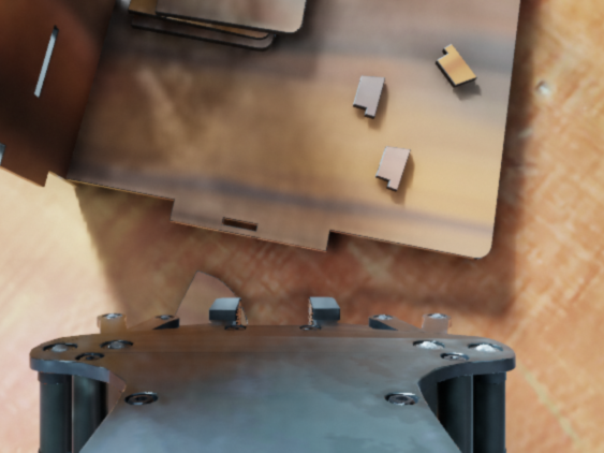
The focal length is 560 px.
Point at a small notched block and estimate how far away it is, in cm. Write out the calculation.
Position in the image: (372, 86)
Opposite edges: (364, 110), (373, 76)
Size in pixels = sqrt((373 - 364)^2 + (110 - 76)^2) = 35 px
True size: about 1.4 cm
Depth = focal length * true size / size in pixels = 560 * 1.4 / 35 = 22.4 cm
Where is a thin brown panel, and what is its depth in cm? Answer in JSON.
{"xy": [140, 0], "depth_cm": 22.9}
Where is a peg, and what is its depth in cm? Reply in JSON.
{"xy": [392, 158], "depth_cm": 21.9}
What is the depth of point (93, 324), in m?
0.223
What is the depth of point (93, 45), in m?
0.223
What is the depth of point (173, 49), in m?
0.231
